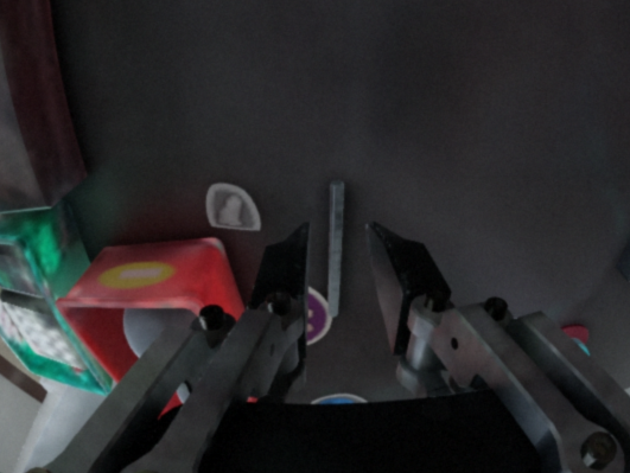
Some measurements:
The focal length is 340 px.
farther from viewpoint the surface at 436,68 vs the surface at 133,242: surface at 133,242
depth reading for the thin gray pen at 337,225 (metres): 0.168
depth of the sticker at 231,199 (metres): 0.164
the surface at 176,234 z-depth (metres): 0.178
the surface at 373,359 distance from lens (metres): 0.244
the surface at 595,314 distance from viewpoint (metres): 0.226
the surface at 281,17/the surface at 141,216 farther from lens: surface at 141,216
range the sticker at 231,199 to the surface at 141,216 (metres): 0.057
